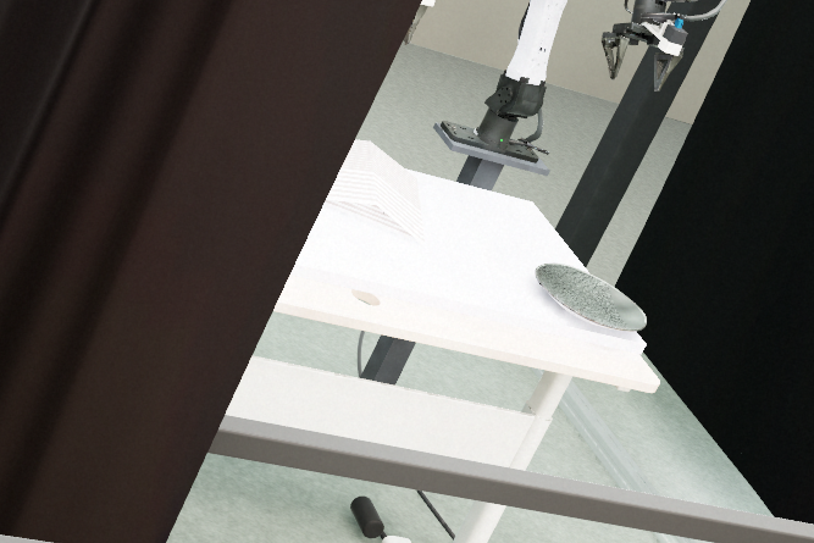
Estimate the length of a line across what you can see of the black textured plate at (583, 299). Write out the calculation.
Real size ~ 20.8 cm
Edges: (534, 271), (645, 326)
Size in pixels = sqrt((645 - 534)**2 + (326 - 271)**2) = 124 px
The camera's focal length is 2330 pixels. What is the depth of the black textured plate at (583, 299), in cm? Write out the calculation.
Depth = focal length * real size / size in pixels = 2330 * 20.8 / 124 = 390.8 cm
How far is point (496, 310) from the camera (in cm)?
379.7
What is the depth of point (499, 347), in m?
3.720
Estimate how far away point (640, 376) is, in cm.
385.5
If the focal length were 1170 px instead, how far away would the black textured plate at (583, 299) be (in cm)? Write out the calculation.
Depth = focal length * real size / size in pixels = 1170 * 20.8 / 124 = 196.3 cm
